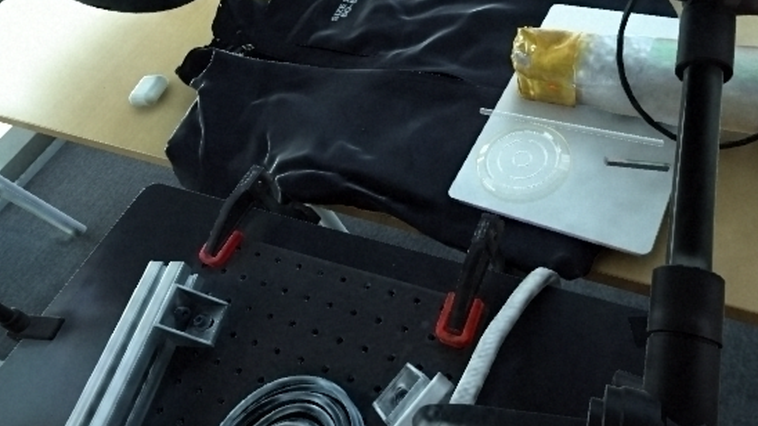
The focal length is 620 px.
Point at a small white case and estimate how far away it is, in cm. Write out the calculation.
Pixel: (148, 93)
Endpoints: (138, 104), (160, 74)
Size in pixels = √((160 − 138)² + (104 − 74)²) = 37 px
Physical size ≈ 5.5 cm
Depth = focal length × physical size ÷ size in pixels = 620 × 5.5 ÷ 37 = 92.2 cm
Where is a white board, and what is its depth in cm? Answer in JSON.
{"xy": [601, 204], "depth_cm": 56.9}
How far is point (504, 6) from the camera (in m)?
0.779
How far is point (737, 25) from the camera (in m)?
0.689
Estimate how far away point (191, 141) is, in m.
0.790
